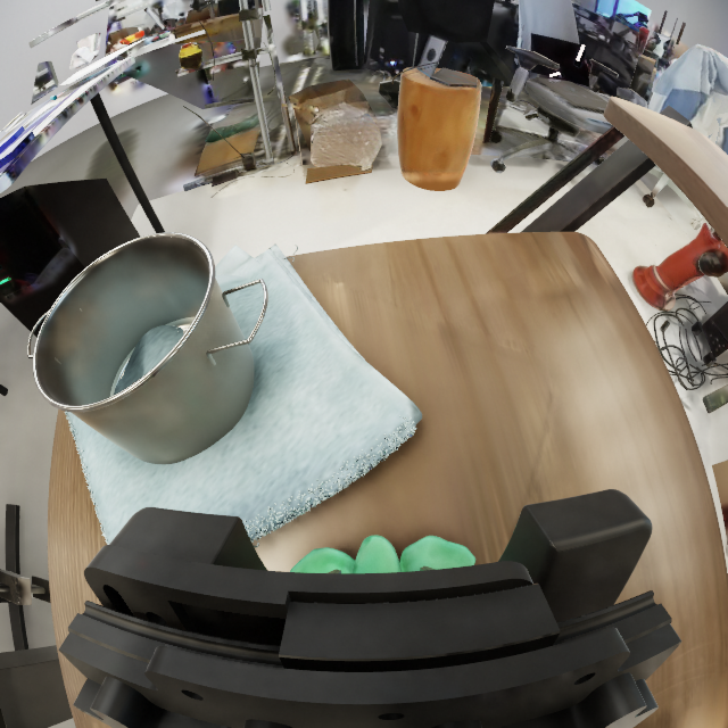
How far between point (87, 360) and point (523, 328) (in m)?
0.260

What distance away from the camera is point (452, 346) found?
212mm

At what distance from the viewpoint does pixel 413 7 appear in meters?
0.782

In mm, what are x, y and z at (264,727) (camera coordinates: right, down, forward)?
(-10, 38, 23)

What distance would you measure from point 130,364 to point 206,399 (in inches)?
3.64

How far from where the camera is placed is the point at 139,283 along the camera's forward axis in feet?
0.543

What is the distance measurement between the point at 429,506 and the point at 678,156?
0.743 feet

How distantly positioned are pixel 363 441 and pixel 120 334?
151 millimetres

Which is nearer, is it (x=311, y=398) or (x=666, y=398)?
(x=311, y=398)

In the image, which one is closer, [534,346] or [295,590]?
[295,590]

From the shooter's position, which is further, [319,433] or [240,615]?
[319,433]

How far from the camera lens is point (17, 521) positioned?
69.9 cm

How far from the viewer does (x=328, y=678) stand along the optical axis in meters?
0.024

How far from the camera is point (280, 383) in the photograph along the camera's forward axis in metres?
0.171

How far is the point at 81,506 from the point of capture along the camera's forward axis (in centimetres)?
16.5

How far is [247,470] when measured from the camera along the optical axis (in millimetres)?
152

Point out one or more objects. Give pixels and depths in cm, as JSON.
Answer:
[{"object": "steel pot", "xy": [152, 273], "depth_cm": 16.4}]

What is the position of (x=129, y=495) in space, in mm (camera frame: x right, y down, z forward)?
(-113, 63, 140)
